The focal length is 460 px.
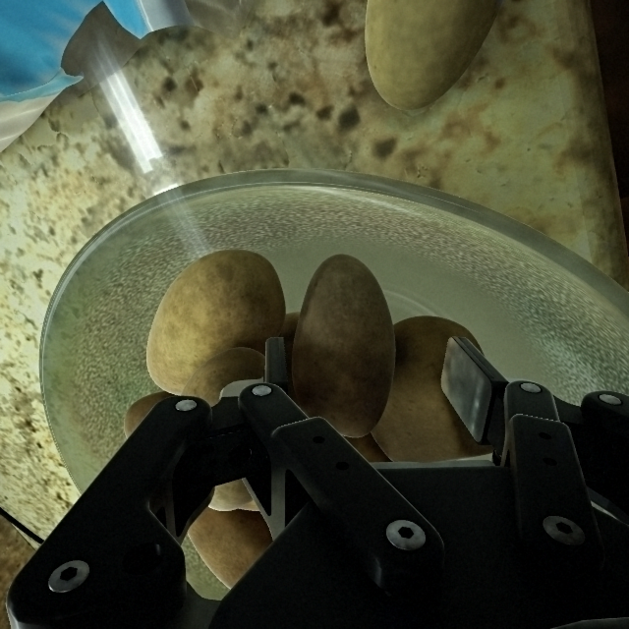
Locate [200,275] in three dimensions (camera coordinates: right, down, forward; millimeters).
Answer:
(-48, -16, 193)

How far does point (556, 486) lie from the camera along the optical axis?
8.1 centimetres

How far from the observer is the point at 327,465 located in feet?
0.277

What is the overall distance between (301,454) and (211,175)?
0.203 meters

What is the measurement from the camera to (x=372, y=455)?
0.882 ft

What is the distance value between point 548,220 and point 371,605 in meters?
0.203

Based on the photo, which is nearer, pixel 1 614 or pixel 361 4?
pixel 361 4

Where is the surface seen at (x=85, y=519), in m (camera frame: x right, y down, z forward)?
(-0.038, 0.034, 0.076)

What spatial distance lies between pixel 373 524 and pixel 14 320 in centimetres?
37.8

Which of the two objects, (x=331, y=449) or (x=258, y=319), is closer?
(x=331, y=449)

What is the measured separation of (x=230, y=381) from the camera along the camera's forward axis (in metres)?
0.177

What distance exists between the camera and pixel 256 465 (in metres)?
0.118

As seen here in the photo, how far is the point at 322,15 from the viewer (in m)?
0.202

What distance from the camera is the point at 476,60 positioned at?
19.5cm

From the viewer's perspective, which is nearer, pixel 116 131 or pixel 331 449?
pixel 331 449

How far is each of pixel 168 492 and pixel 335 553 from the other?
0.125 ft

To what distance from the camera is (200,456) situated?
0.110m

